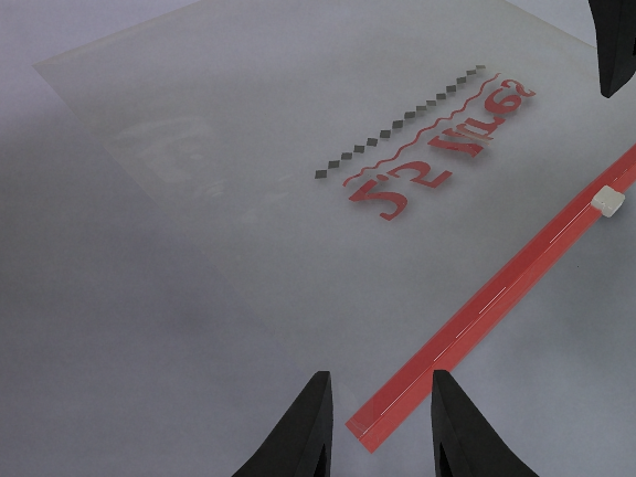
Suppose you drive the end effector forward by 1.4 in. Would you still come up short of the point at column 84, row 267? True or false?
true

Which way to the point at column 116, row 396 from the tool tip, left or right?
left

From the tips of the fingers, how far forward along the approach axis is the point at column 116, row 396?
4 cm

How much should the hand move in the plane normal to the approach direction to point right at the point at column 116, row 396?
left 9 cm and down 4 cm

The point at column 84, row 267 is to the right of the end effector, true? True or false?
false

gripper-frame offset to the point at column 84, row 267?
left 12 cm, down 2 cm and forward 9 cm

